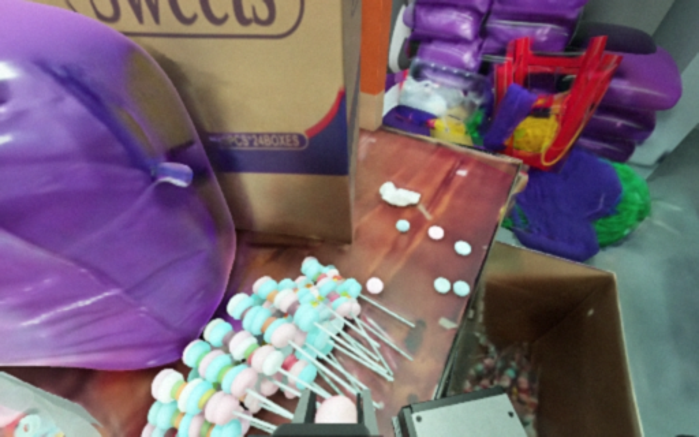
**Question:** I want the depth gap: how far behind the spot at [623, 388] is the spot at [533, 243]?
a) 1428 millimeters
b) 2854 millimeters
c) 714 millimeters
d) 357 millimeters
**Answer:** c

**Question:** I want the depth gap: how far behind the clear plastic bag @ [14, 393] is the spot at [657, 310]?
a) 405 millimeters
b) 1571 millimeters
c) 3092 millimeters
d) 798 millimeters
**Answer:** d

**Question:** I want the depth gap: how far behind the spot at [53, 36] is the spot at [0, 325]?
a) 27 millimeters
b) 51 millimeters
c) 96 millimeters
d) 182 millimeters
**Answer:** b

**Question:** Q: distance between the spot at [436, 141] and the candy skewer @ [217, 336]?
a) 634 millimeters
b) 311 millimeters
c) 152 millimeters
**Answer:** a

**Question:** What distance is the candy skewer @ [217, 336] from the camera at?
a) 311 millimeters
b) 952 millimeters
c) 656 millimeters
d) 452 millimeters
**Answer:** a

